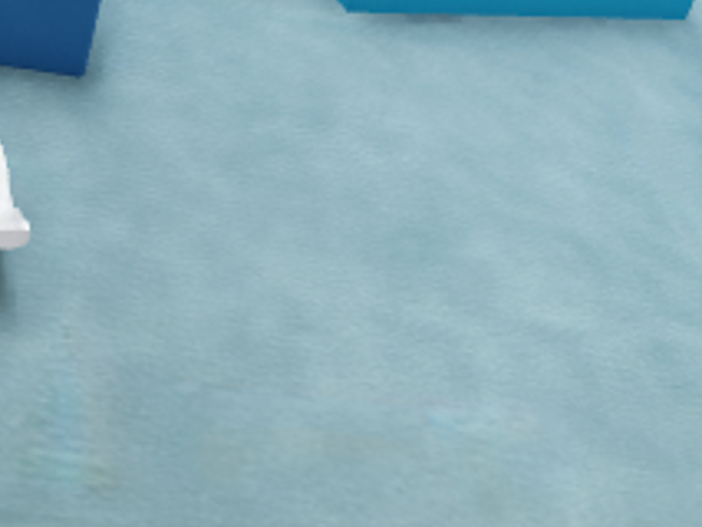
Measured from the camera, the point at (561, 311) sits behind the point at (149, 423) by 9 centimetres.
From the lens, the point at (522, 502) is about 42 centimetres away.
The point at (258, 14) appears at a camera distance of 59 centimetres.
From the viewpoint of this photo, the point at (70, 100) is 51 centimetres away.
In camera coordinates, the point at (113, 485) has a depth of 39 centimetres.
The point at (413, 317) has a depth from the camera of 47 centimetres.
